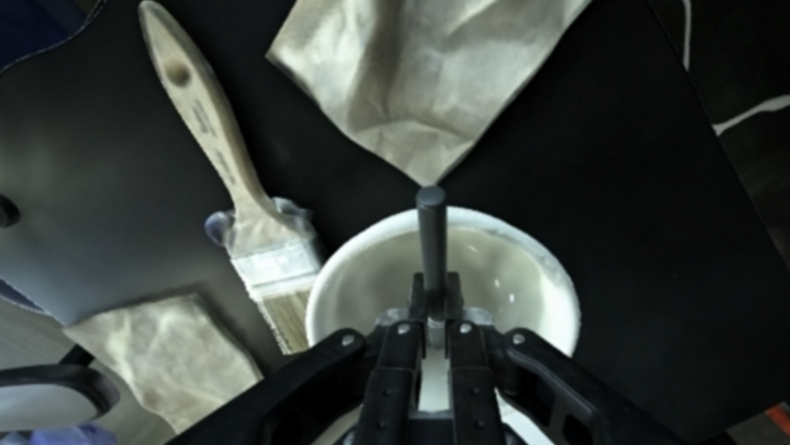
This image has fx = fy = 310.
<question>Is it a move to the right to line the TCP up with the paint brush @ 279,251? Write 1 for yes and 0 for no.</question>
<answer>0</answer>
<question>How far sideways must you move the gripper to be aligned with the beige cloth @ 183,380?</question>
<answer>8.0 inches left</answer>
<question>How deep is the paint brush @ 279,251 relative to the fingertips, in the gripper's pointing direction?</question>
<answer>1.4 inches</answer>
<question>Along the gripper's axis, how far is the beige cloth @ 183,380 ahead of the jaws?</question>
<answer>1.6 inches</answer>
<question>Up or down, and how much, to bring the fingers in line with the beige cloth @ 183,380 in the wrist camera picture?</question>
<answer>4.6 inches down</answer>
<question>Is the paint brush @ 279,251 higher or lower than the gripper's aim point in the wrist camera, and by what distance?</question>
<answer>0.1 inches up</answer>
